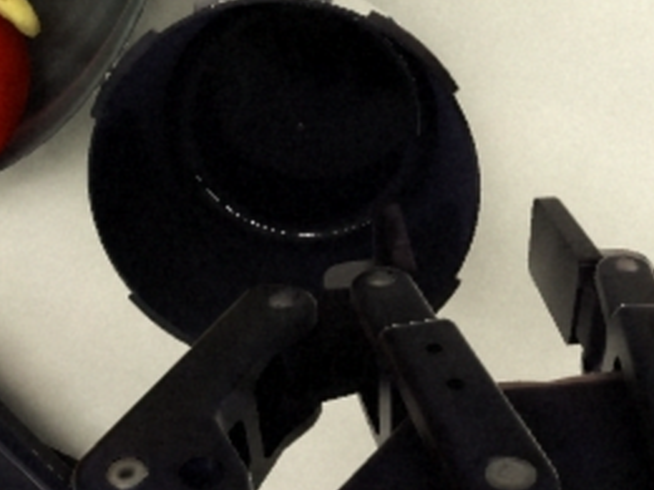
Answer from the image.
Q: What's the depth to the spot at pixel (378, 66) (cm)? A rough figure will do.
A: about 25 centimeters
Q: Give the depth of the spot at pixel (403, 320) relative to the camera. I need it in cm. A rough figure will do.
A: about 11 centimeters
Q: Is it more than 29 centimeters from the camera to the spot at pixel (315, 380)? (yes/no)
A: no
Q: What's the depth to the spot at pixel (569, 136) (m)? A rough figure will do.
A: about 0.26 meters
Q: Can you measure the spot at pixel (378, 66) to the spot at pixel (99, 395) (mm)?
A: about 213 millimeters
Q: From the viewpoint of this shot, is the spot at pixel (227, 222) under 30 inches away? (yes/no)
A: yes
